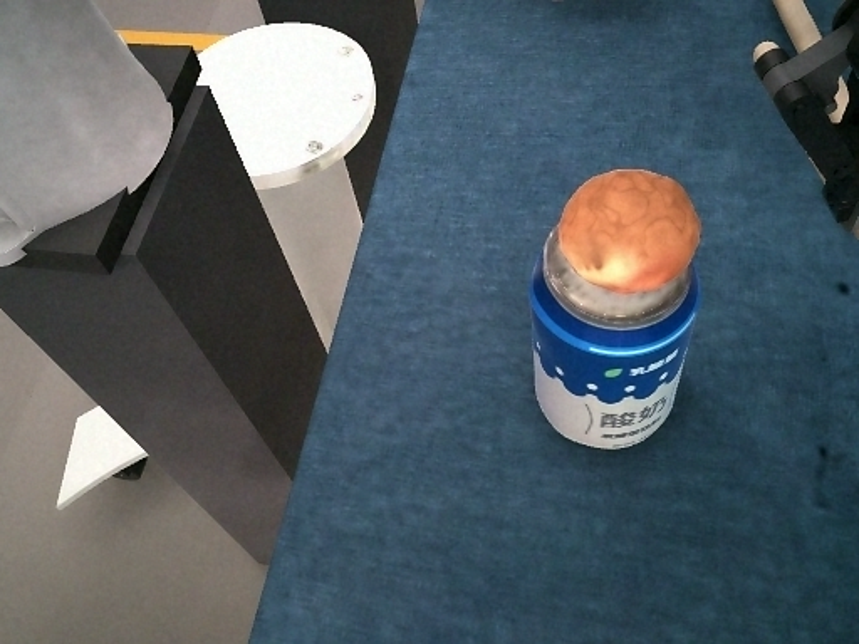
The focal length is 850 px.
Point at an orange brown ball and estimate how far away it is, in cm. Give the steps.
Position in the image: (623, 207)
Opposite edges: (564, 208), (694, 252)
Size in pixels = sqrt((694 - 564)**2 + (252 - 208)**2) = 137 px
Real size ~ 4.7 cm
Depth = focal length * real size / size in pixels = 850 * 4.7 / 137 = 29.2 cm
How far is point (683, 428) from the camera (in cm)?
40.1
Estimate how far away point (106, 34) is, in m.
0.48
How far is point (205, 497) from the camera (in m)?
0.91
